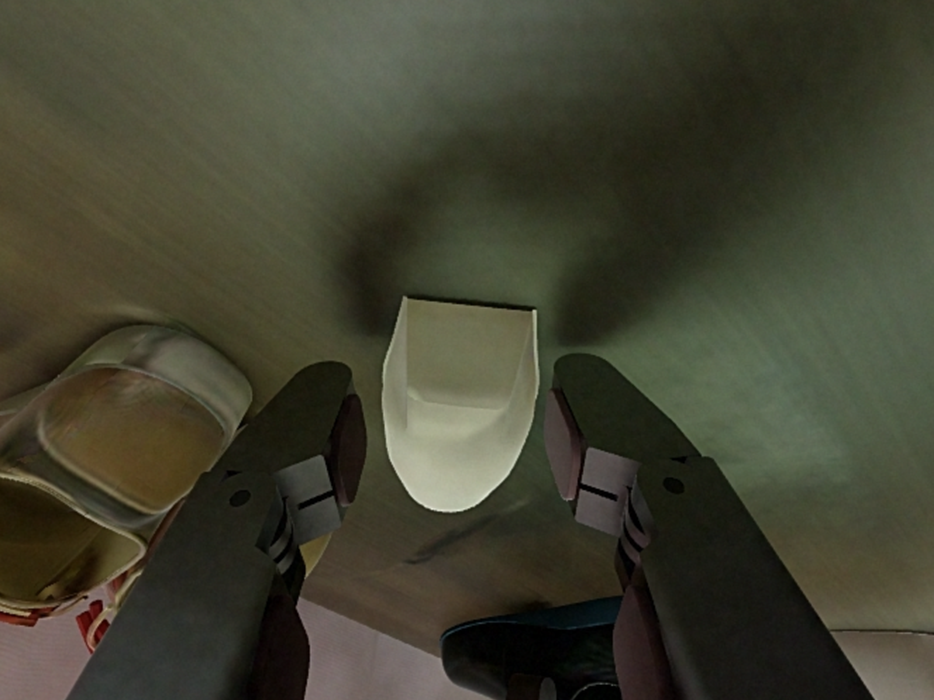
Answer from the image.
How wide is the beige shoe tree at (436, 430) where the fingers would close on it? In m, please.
roughly 0.069 m

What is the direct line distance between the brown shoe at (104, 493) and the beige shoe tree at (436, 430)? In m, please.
About 0.139 m, straight-line.

